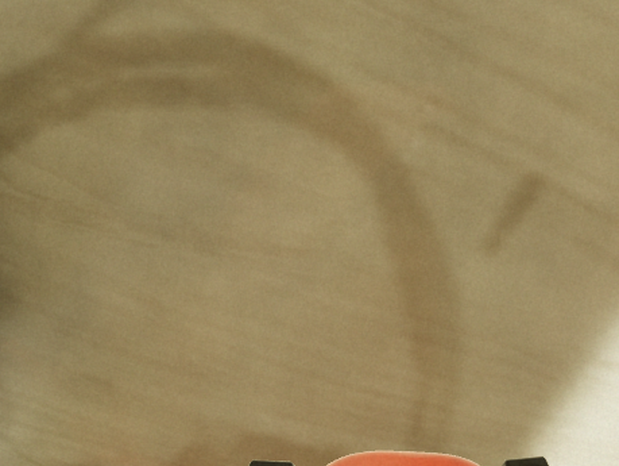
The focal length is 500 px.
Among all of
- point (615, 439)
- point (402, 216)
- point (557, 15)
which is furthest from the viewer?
point (615, 439)

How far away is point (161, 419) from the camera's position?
0.478ft

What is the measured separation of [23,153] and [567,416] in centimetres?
16.8

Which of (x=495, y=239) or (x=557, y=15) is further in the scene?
(x=495, y=239)

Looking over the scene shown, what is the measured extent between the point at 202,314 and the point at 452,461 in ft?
0.246

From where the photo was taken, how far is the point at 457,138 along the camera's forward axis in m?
0.098

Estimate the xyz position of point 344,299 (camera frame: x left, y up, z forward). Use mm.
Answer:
(-8, -16, 118)

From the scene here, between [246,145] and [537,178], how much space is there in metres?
0.063

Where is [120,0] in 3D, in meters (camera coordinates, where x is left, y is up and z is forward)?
(0.040, 0.047, 0.091)

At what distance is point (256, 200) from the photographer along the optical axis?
109mm

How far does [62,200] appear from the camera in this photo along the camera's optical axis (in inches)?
4.47

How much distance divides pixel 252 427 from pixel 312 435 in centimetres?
1.8

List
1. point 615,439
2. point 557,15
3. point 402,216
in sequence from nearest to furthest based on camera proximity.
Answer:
point 557,15, point 402,216, point 615,439

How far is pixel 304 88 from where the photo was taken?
9.7cm

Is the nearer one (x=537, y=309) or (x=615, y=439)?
(x=537, y=309)

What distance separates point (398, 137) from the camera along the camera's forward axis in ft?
0.326

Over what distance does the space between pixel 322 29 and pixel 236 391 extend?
0.097 metres

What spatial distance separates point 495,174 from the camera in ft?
0.330

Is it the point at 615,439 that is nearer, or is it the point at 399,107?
the point at 399,107

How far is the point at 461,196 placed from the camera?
0.340ft

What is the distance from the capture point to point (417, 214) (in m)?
0.107

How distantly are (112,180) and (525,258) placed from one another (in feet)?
0.320

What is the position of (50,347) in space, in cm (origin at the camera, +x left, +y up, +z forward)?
(8.0, -3.4, 13.7)
